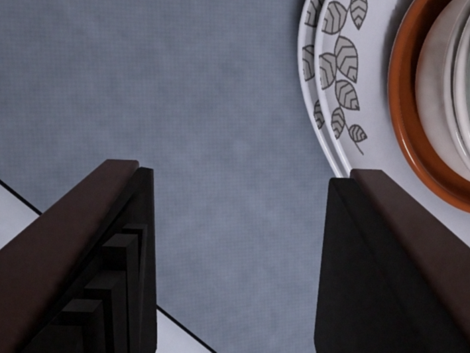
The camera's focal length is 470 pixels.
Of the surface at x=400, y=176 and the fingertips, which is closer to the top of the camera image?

the surface at x=400, y=176

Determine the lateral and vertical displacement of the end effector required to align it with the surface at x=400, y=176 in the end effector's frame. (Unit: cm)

right by 8.5, down by 5.2

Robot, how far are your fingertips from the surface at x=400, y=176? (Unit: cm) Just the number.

20.0

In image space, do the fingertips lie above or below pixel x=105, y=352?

above

